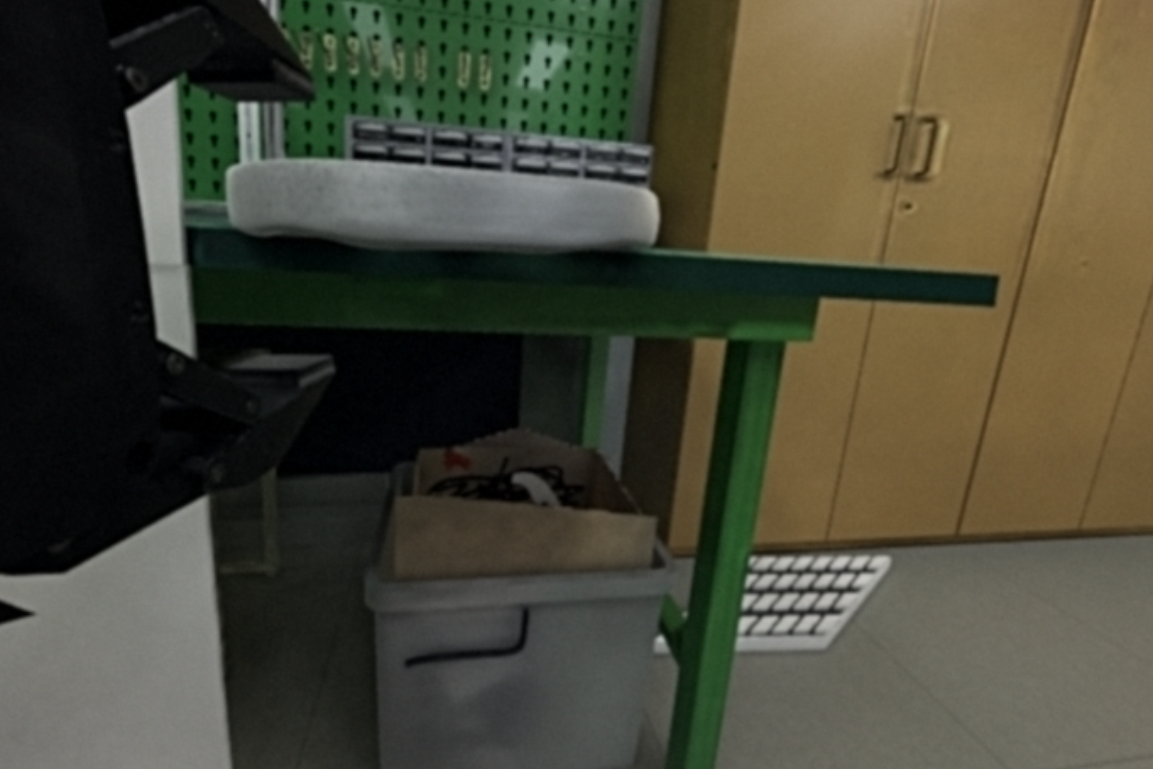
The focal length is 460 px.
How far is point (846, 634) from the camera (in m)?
1.058
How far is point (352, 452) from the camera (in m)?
1.299
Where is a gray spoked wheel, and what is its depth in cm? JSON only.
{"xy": [391, 222], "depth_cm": 20.6}
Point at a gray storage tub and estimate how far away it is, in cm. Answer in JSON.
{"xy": [460, 683], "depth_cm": 66.9}
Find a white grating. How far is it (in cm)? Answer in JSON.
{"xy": [783, 590], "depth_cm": 114.3}
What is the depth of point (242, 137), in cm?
101.4
